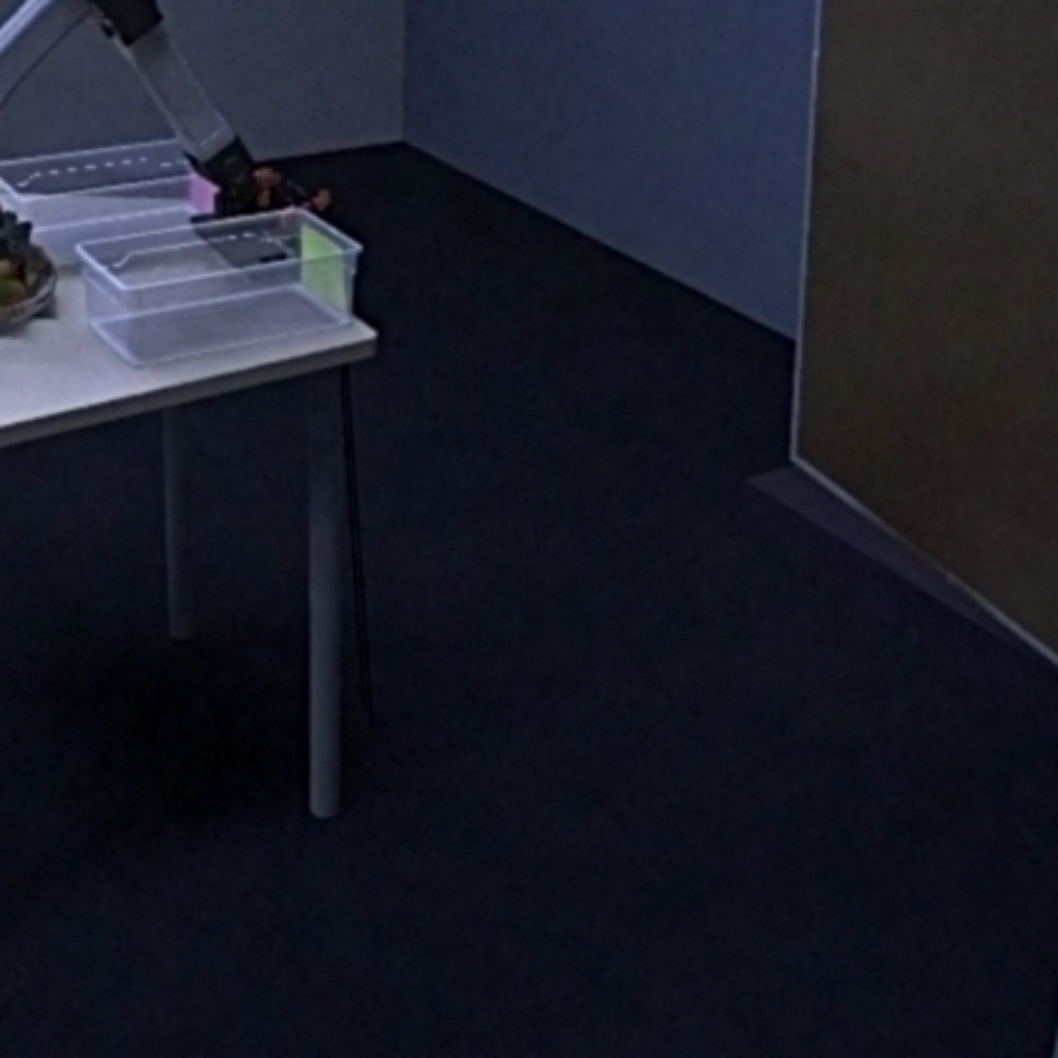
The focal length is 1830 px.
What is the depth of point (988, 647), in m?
2.877
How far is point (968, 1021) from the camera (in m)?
2.214
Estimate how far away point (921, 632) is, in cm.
300.6
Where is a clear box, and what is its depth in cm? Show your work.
Position in the image: (179, 300)
Endpoints: (88, 308), (356, 266)
Apparent span = sqrt((356 - 88)^2 + (308 - 266)^2) = 271 px
Actual span ≈ 33.6 cm
Distance = focal length * actual span / apparent span = 1830 * 33.6 / 271 = 226.9 cm
